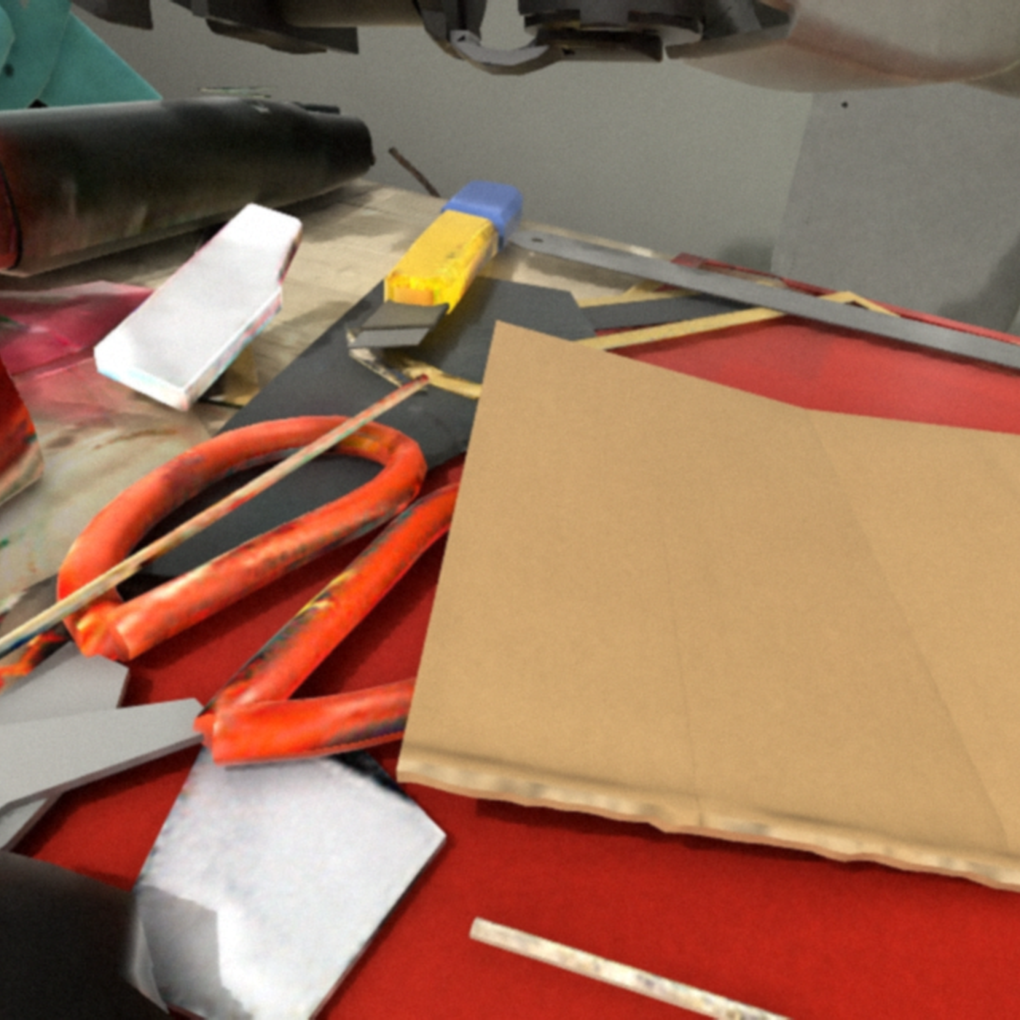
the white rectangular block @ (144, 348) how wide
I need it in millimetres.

I'd estimate 31 mm.

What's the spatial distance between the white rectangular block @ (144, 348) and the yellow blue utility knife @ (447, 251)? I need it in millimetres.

Around 116 mm.

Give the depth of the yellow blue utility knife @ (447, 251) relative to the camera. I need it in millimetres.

Maybe 308 mm.

